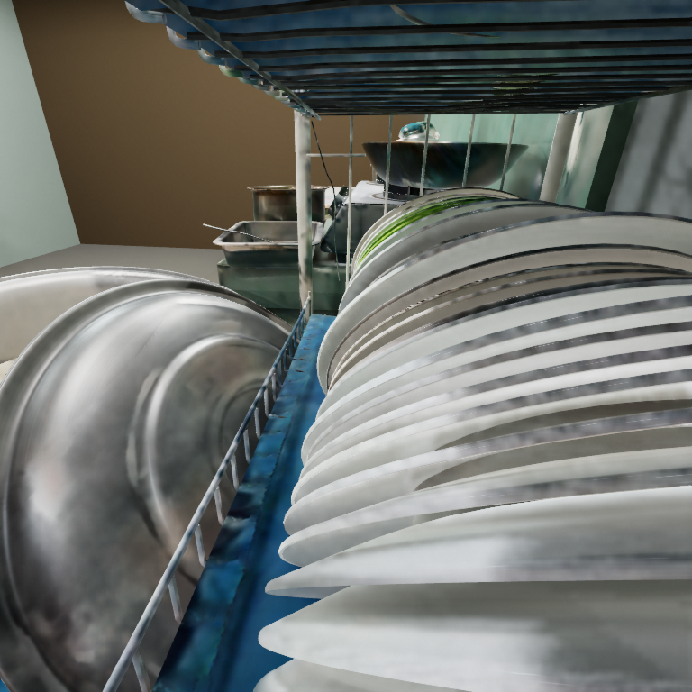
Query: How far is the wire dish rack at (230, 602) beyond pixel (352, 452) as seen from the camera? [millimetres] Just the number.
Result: 107
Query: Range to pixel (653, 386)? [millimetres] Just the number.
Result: 62
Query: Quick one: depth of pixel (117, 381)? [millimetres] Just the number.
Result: 324
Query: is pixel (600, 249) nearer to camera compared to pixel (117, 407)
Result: yes
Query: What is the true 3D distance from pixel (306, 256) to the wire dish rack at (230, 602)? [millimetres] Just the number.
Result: 458
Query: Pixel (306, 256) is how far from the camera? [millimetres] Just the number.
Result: 572
